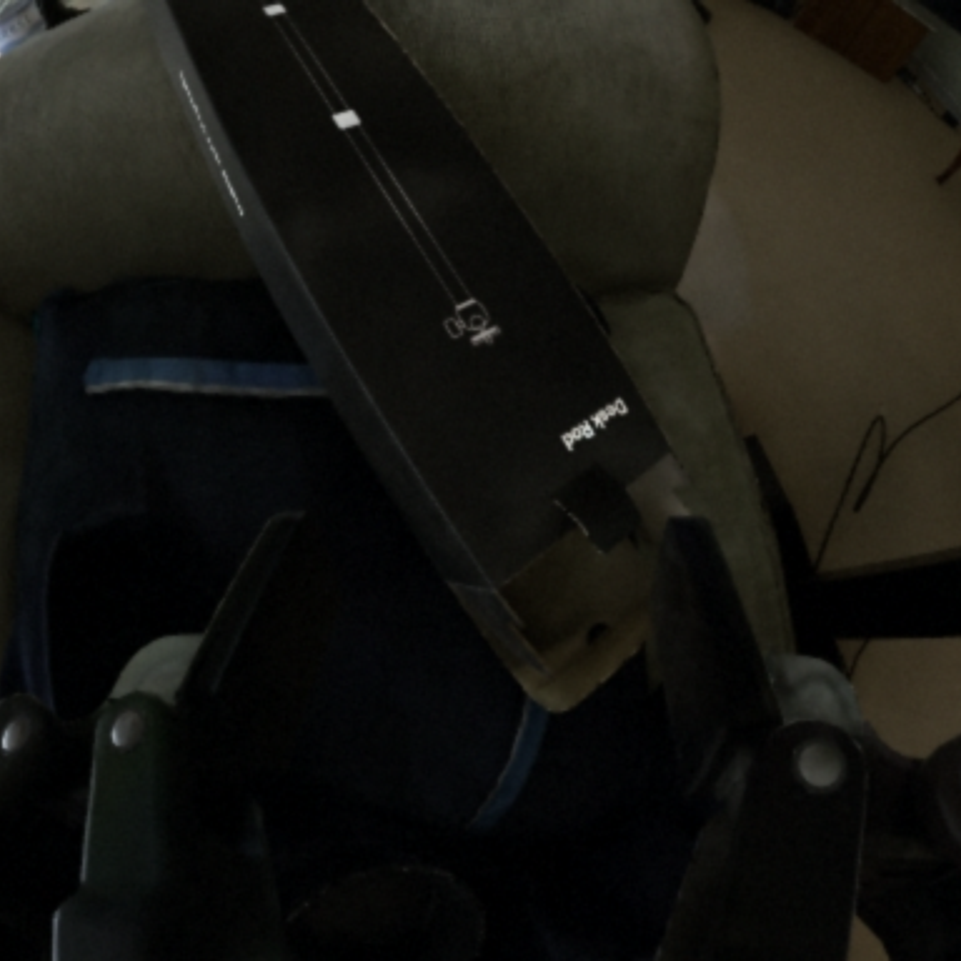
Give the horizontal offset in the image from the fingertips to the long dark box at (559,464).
15 mm to the right
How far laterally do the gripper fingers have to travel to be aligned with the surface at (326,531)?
77 mm to the left
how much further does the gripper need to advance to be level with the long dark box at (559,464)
79 mm
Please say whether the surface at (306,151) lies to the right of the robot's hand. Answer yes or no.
No
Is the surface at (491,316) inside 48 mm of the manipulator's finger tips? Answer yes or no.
No
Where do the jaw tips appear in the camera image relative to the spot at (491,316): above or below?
Below
